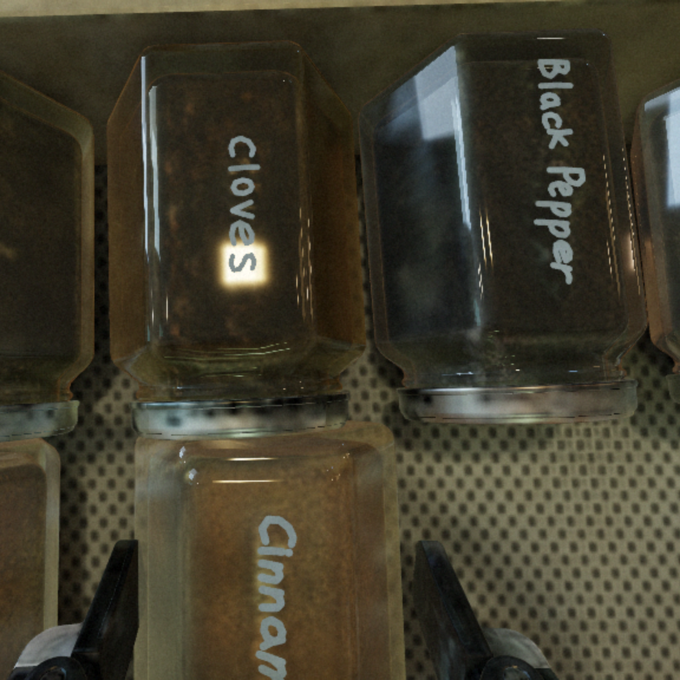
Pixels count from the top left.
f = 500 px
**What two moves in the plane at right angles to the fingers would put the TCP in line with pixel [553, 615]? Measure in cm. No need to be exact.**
That's 10 centimeters right and 4 centimeters down.

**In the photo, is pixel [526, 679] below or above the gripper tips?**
Pixel [526, 679] appears below the gripper tips in the photo.

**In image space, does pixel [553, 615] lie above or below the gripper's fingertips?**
Pixel [553, 615] appears below the gripper's fingertips in the camera image.

